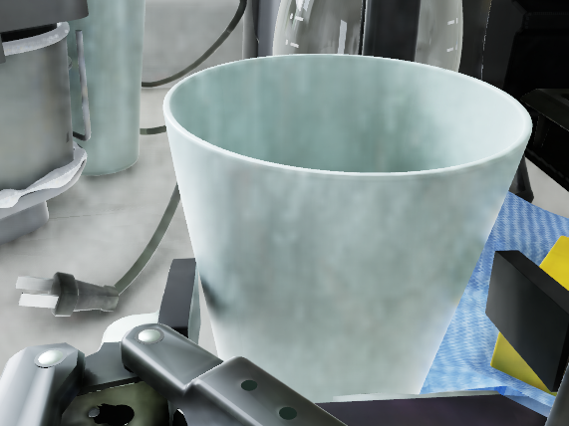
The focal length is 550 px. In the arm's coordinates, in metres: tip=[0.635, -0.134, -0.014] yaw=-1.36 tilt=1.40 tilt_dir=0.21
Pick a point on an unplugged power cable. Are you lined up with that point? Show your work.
Unplugged power cable: at (104, 298)
Where the gripper would land if it went straight down: (326, 366)
Offset right in the image: about -0.091 m
Offset up in the image: about 0.063 m
Image right, in the arm's axes = (cos(yaw), sin(yaw)) = (cos(-1.36), sin(-1.36)) = (0.209, -0.978)
Image up, in the arm's axes = (-sin(yaw), cos(yaw)) = (0.978, 0.209)
Move = offset right * image right + offset up * image up = -0.091 * (0.209, -0.978) + 0.063 * (0.978, 0.209) = (0.043, 0.102) m
Target = tip + move = (0.635, -0.134) + (0.043, 0.102) = (0.678, -0.032) m
Length of the move = sqrt(0.043^2 + 0.102^2) = 0.111 m
Lined up (within 0.02 m)? 0.111 >= 0.02, so no
